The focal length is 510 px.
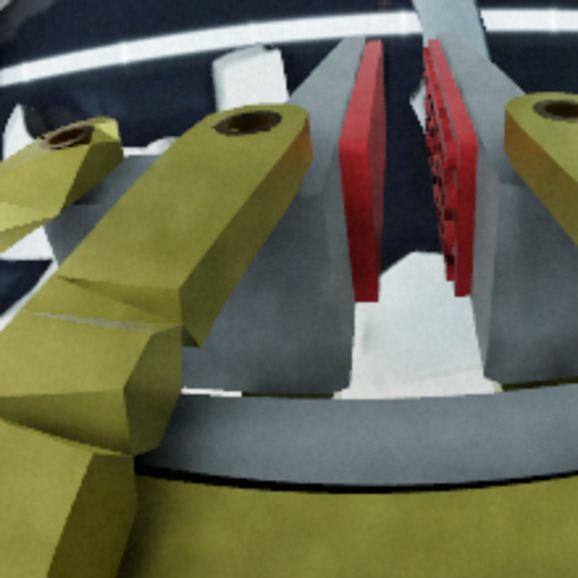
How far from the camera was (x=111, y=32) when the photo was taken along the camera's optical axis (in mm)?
150

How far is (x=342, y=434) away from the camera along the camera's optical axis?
22 mm

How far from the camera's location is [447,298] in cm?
14.4

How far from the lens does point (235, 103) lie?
0.142 metres

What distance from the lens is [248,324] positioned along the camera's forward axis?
1.95 inches

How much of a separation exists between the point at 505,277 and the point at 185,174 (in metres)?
0.028

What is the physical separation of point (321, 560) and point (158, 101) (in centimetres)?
15.7

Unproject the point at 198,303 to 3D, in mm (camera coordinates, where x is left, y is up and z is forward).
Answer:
(5, -1, 27)

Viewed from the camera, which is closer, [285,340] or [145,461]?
[145,461]

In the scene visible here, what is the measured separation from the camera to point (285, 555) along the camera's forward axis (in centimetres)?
1.8

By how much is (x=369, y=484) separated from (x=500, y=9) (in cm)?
14.5

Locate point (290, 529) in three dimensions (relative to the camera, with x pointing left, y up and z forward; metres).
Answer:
(0.000, -0.009, 0.019)

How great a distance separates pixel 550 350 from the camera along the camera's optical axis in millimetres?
46

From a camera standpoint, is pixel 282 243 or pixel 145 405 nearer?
pixel 145 405

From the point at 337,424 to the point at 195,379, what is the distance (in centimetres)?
3.6

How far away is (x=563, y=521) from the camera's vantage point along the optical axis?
16mm

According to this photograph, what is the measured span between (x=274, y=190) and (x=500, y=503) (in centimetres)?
2.5

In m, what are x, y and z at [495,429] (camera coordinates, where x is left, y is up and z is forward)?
(-0.009, -0.007, 0.021)

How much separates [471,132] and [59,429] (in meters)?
0.046

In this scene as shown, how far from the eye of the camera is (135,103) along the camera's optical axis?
6.07 inches
